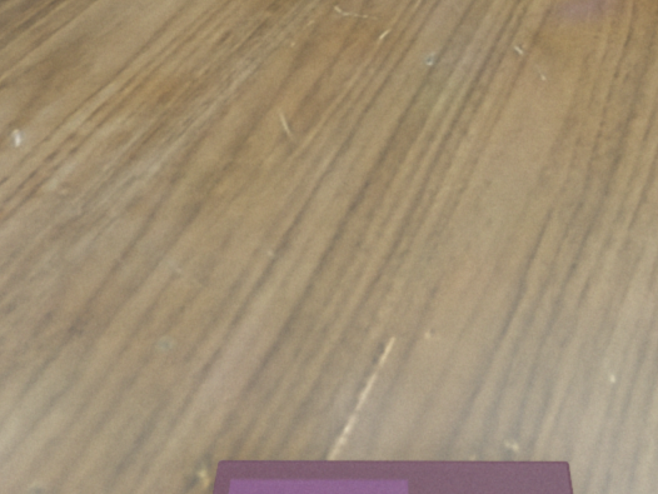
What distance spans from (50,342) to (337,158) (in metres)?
0.102

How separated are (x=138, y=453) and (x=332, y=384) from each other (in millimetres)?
49

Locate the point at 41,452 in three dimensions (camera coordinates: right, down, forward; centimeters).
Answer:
(-6.7, 4.8, 20.9)

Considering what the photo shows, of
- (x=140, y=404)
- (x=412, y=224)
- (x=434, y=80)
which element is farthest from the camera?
(x=434, y=80)

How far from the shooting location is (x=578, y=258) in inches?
9.36

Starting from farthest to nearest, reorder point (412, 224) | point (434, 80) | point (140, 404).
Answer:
point (434, 80)
point (412, 224)
point (140, 404)

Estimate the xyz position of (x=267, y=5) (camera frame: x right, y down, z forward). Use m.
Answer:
(-0.025, -0.099, 0.336)

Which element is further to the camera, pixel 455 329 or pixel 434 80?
pixel 434 80

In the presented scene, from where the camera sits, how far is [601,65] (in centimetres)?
30.0

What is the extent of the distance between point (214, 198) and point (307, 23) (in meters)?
0.101

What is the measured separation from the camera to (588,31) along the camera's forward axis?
31.5 cm

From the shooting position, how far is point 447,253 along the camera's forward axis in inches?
9.54

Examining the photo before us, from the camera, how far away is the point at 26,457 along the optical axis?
0.684 feet

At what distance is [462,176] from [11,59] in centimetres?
17.6

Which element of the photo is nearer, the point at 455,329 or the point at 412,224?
the point at 455,329

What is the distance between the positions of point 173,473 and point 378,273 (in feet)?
0.252

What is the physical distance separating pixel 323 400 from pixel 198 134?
11.4cm

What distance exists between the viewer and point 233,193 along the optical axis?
264mm

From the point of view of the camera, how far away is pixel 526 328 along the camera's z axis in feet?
0.731

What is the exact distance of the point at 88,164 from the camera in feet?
0.908

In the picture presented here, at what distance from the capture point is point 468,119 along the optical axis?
28.2cm

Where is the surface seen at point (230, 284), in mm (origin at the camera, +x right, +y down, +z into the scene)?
(-27, 10, 240)
